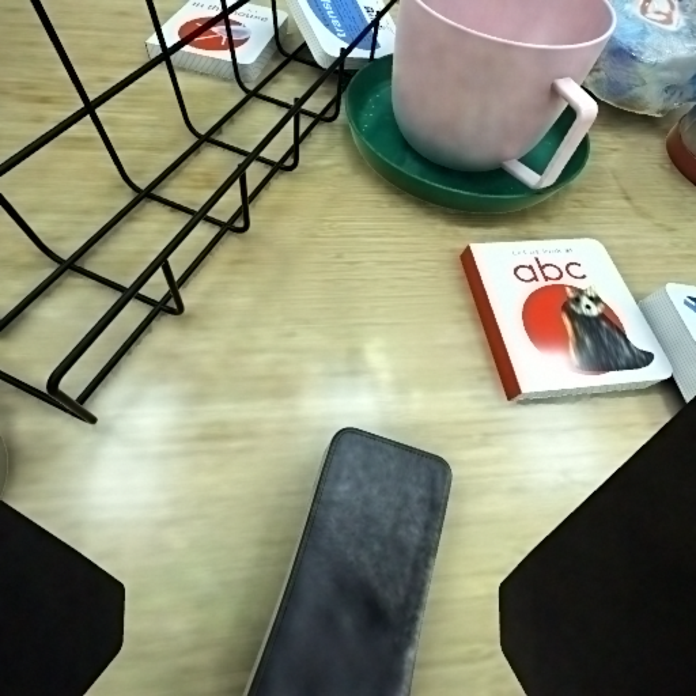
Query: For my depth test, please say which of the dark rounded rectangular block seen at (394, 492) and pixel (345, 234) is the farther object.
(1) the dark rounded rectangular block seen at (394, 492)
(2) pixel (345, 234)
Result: 2
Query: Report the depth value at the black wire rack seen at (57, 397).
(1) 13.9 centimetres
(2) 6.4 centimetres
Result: 1
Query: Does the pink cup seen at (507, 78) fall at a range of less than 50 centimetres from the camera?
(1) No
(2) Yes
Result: 2
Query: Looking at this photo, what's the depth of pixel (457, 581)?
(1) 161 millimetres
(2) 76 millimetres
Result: 1
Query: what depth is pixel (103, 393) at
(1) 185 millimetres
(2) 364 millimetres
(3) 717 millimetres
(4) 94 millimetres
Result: 1
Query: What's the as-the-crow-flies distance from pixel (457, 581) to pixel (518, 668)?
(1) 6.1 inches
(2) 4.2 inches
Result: 2
